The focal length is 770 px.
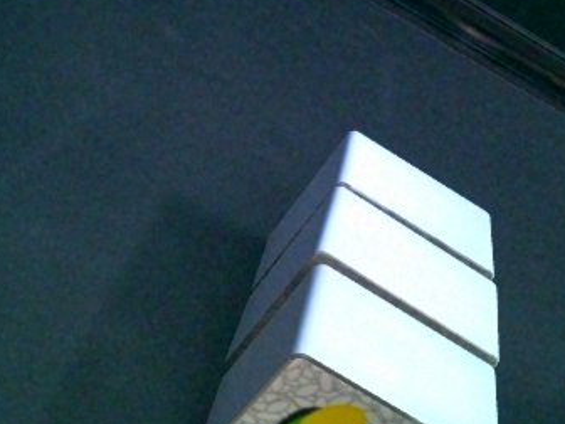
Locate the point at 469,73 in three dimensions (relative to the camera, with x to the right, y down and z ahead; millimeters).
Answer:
(82, -60, 338)

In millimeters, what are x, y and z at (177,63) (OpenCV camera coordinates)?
(-30, -42, 217)

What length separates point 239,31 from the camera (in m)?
0.251

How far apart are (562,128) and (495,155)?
7.8 centimetres

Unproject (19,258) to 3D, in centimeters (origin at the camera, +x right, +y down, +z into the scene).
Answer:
(-4.9, 0.9, 14.1)

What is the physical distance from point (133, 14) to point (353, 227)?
0.119 m

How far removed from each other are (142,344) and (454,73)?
0.226 m

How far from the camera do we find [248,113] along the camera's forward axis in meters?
0.218

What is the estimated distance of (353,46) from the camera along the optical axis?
0.291 meters

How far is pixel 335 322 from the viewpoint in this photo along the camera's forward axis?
117 millimetres

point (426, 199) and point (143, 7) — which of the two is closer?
point (426, 199)

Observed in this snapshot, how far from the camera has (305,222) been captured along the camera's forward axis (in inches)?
6.03

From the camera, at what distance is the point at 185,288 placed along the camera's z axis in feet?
0.520

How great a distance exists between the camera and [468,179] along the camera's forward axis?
26.4 cm

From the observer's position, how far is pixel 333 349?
0.113 metres

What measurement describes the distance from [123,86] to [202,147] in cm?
2.6

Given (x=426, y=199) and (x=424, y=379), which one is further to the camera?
(x=426, y=199)

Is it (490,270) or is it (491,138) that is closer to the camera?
(490,270)

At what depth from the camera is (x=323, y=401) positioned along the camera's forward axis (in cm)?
11.3

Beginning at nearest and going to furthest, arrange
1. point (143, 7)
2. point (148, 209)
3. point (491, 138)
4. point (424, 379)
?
point (424, 379), point (148, 209), point (143, 7), point (491, 138)

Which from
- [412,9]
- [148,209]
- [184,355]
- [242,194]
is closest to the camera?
[184,355]

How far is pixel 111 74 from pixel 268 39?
0.076m
